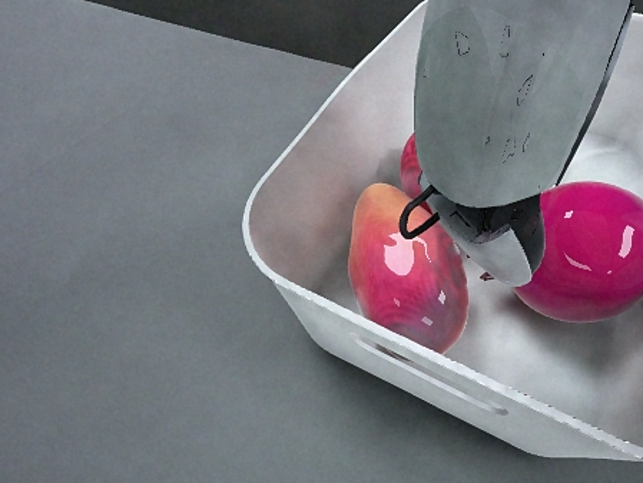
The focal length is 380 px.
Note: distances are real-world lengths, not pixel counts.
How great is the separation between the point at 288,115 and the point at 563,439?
0.337m

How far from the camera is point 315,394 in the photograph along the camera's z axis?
0.712 ft

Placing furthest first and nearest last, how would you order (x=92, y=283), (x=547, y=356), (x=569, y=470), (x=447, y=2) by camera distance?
(x=92, y=283)
(x=547, y=356)
(x=569, y=470)
(x=447, y=2)

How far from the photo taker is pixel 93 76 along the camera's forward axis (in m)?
0.465

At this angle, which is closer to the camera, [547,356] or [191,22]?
[547,356]

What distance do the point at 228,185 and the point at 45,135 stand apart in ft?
0.693

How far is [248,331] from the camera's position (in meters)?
0.247

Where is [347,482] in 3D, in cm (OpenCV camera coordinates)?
(1.4, 12.2, 18.8)

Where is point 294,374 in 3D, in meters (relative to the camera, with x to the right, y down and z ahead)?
(-0.015, 0.079, 0.226)

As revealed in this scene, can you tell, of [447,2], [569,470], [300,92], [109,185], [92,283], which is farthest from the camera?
[300,92]

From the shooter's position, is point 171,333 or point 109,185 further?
point 109,185

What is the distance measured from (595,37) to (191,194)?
30.5 centimetres

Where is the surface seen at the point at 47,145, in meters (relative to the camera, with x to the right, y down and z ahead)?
(-0.256, -0.089, 0.395)

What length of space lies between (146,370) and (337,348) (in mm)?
121

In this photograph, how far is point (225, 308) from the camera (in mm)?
260

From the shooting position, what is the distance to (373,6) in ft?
1.813

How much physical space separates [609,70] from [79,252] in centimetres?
33.5

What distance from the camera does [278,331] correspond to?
244 millimetres

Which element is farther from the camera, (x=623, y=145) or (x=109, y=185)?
(x=109, y=185)

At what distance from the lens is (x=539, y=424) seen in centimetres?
12.8

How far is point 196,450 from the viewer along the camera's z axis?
0.209 metres

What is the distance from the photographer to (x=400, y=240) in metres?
0.200

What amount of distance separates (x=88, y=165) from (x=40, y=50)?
258 millimetres
